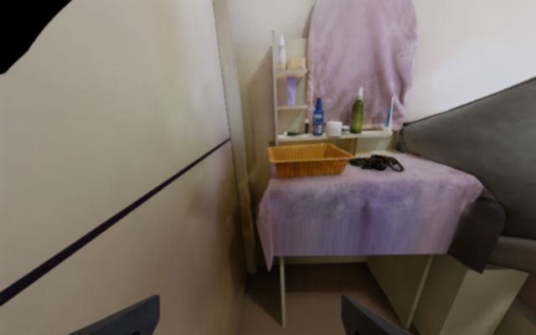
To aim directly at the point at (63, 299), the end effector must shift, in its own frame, down.
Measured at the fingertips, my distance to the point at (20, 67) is 25.9 centimeters.
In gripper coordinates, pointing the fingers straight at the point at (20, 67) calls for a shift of 19.8 centimeters to the left and 15.8 centimeters up.
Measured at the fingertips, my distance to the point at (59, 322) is 21.4 centimeters.
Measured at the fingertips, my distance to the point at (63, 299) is 20.9 centimeters.
